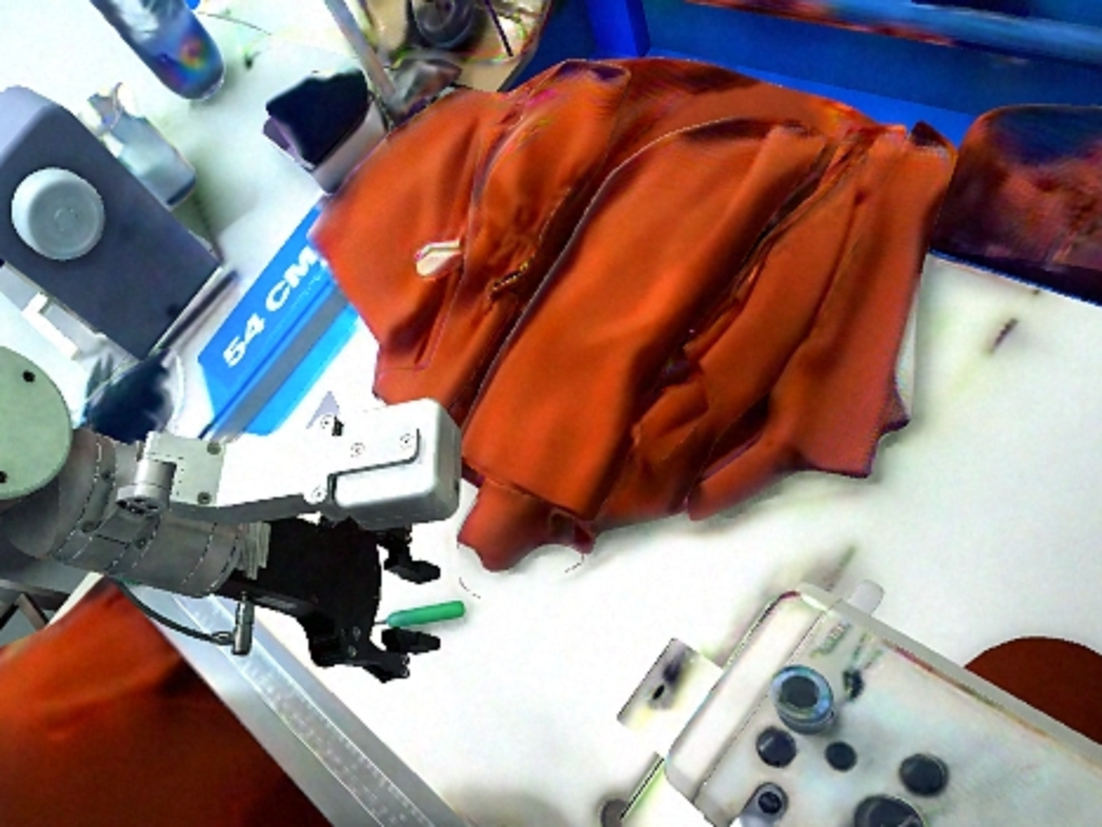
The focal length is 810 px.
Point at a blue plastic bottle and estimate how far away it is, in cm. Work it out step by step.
Position in the image: (147, 36)
Edges: (139, 58), (192, 12)
Apparent size = √((192 - 139)² + (58 - 12)²) = 70 px
Real size ≈ 7.6 cm
Depth = focal length × real size / apparent size = 810 × 7.6 / 70 = 87.9 cm
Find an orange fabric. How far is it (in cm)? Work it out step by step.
Position in the image: (594, 335)
Edges: (512, 490), (744, 115)
Apparent size = √((744 - 512)² + (490 - 115)²) = 441 px
Real size ≈ 28.9 cm
Depth = focal length × real size / apparent size = 810 × 28.9 / 441 = 53.1 cm
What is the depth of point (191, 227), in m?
0.854
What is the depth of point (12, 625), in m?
1.790
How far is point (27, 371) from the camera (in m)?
0.297
